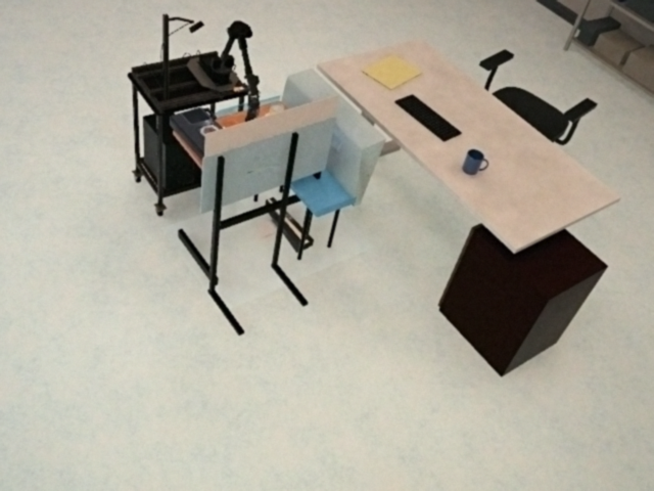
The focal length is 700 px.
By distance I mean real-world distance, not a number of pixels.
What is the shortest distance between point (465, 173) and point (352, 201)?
21.82 inches

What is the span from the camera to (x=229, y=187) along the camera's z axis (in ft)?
9.964

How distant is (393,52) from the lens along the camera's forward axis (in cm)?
394.1

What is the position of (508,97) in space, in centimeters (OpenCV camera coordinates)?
(109.9, -89.5, 426.5)

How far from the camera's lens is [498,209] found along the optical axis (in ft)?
10.351

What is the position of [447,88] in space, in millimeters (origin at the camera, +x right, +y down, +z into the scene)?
(644, -841, 3775)

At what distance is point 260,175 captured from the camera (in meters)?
3.108

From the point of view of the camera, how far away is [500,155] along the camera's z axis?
3434mm

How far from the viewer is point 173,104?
3.256 metres

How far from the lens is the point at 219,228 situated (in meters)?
3.150

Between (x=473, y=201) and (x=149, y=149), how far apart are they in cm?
168.9

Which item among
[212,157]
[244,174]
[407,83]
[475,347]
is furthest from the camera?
[407,83]

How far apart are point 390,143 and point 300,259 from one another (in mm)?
1189

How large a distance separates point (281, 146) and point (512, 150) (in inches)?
46.85

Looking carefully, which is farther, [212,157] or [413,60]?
[413,60]

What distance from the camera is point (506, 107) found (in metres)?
3.738

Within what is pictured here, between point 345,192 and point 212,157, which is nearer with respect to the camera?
point 212,157

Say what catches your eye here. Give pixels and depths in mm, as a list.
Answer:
- desk mug (473,154): 3295 mm
- computer keyboard (416,108): 3565 mm
